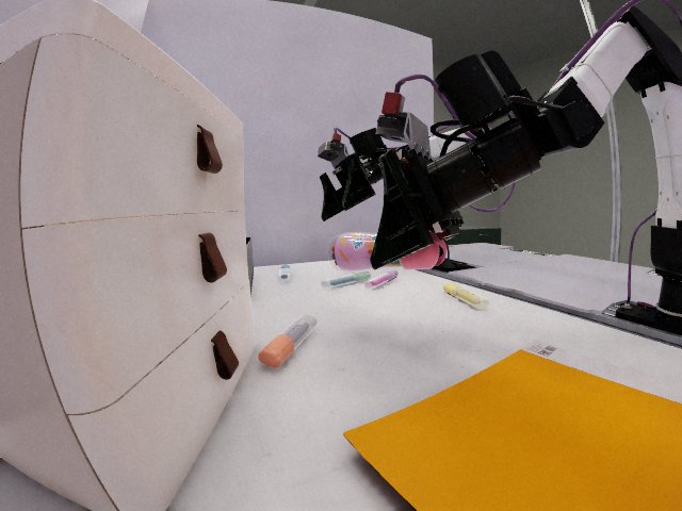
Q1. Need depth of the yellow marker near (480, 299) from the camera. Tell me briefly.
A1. 0.439 metres.

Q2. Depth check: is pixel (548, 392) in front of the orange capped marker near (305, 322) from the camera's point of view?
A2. yes

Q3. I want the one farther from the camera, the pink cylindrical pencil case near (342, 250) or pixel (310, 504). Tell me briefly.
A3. The pink cylindrical pencil case near (342, 250) is more distant.

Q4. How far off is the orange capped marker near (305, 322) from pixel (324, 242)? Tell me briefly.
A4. roughly 0.646 metres

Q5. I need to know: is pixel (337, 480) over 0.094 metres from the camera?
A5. yes

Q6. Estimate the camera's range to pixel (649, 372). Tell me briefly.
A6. Close to 0.193 metres.

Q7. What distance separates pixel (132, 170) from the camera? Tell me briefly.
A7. I'd say 0.122 metres.

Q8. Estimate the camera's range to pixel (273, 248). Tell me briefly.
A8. Somewhere near 0.946 metres.

